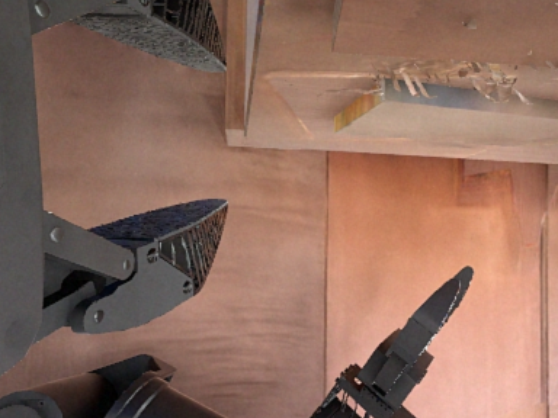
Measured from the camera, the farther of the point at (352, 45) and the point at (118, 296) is the point at (352, 45).
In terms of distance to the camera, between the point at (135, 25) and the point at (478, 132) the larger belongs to the point at (478, 132).
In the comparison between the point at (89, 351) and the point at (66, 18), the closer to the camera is the point at (66, 18).
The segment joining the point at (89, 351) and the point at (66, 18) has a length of 59 cm.
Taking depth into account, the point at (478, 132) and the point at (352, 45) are 23 cm apart.
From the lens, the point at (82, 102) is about 63 cm away.
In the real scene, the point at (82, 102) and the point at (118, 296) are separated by 56 cm, point to point.
